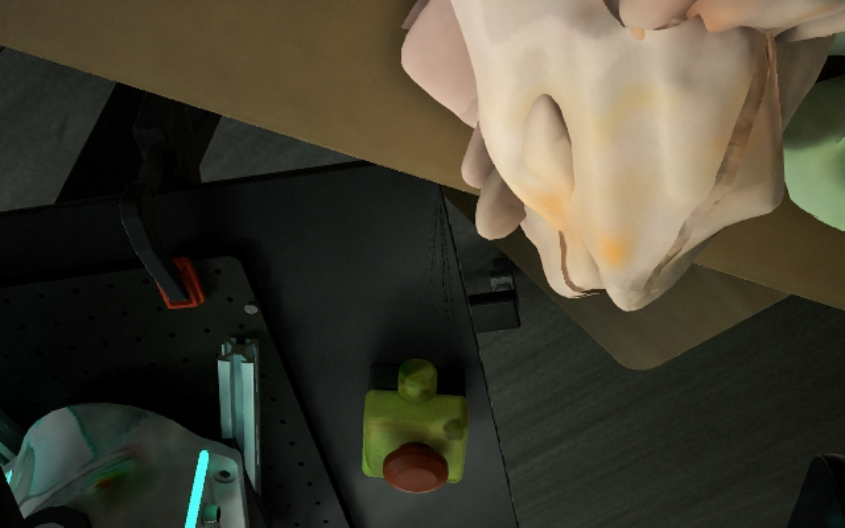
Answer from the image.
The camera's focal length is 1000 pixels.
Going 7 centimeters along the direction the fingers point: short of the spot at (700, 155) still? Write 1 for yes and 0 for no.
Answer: 1
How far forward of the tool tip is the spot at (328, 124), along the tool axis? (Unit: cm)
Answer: About 27.8 centimeters
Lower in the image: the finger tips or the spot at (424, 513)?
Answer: The spot at (424, 513)
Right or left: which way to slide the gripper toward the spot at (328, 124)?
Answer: Left
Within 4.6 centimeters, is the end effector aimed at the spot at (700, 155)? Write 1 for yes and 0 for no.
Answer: 0
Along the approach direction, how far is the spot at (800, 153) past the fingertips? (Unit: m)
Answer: About 0.244 meters
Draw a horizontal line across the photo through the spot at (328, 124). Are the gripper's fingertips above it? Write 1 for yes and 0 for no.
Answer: 0
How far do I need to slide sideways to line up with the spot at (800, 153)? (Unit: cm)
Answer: Right: 15.0 centimeters
